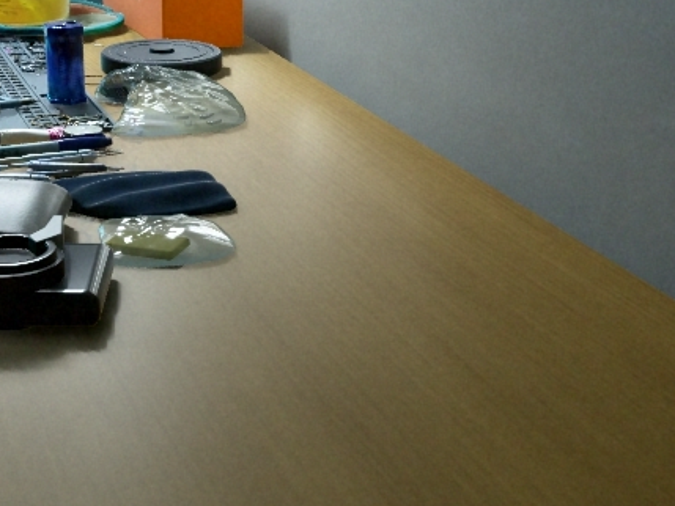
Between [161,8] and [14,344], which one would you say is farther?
[161,8]

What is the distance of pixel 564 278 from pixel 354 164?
0.850ft

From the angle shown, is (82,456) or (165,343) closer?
(82,456)

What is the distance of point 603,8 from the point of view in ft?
2.806

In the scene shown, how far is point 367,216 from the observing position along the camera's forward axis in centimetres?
92.7

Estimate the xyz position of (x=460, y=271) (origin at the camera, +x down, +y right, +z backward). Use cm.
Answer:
(1.1, 7.3, -83.4)

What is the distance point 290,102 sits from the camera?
3.976 feet

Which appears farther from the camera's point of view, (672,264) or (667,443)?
(672,264)

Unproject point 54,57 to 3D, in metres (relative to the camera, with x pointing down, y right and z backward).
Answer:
(-0.163, -0.236, -1.164)

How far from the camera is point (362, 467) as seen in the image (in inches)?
23.85

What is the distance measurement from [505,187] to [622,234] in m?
0.153

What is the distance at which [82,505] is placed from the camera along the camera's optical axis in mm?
570

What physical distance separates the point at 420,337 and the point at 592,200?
207 millimetres

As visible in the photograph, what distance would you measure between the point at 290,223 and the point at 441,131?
228 millimetres

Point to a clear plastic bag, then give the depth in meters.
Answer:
[165,107], 1.114 meters

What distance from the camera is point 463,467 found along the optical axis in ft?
1.994

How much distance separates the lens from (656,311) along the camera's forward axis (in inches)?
30.74

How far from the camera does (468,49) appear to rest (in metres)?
1.034
